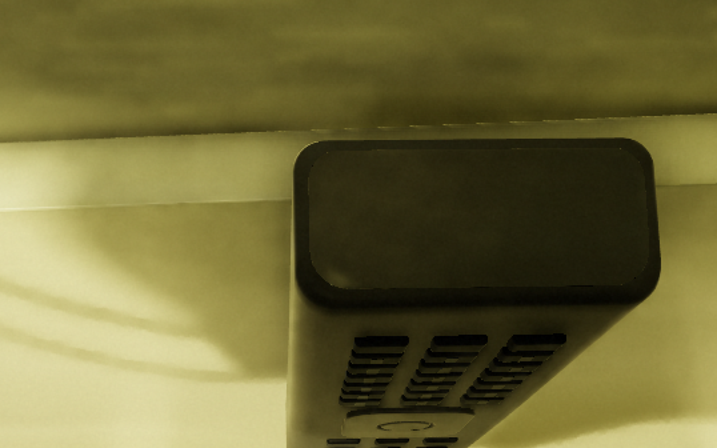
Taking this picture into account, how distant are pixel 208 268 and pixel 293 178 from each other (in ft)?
0.200

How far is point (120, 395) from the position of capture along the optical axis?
31.9cm

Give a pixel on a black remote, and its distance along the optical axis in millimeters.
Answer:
(444, 344), 157 millimeters

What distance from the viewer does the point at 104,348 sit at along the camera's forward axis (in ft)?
0.850

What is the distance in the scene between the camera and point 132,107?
0.163m

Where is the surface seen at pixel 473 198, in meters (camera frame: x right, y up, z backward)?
(0.016, 0.004, -0.144)

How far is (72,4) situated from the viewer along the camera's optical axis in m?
0.134

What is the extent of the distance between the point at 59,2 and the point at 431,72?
0.186 feet

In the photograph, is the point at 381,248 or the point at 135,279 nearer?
the point at 381,248

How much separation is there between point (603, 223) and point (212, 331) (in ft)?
0.415

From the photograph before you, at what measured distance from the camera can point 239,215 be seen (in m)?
0.173

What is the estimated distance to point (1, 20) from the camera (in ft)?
0.450

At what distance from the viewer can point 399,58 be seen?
0.499 feet

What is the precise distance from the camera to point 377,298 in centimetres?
14.0

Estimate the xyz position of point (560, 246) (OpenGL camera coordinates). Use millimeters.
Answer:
(29, -3, -144)

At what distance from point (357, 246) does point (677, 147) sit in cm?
6.2
